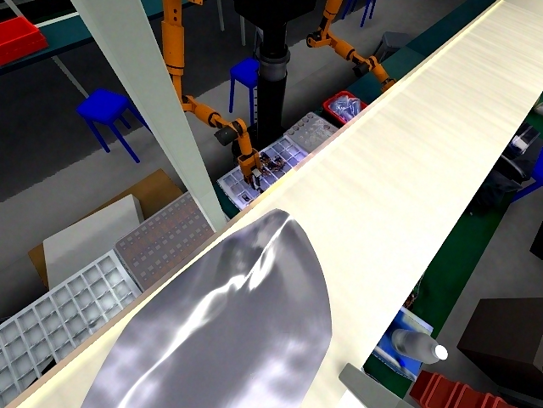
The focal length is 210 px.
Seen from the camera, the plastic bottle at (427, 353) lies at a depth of 57.7 cm.
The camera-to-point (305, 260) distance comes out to 49.5 cm.
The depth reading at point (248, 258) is 47.9 cm.
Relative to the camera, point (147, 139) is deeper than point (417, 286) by 119.2 cm.
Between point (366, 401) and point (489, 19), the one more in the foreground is point (366, 401).
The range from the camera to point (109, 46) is 14.7 cm.
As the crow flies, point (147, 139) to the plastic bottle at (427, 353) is 244.9 cm.
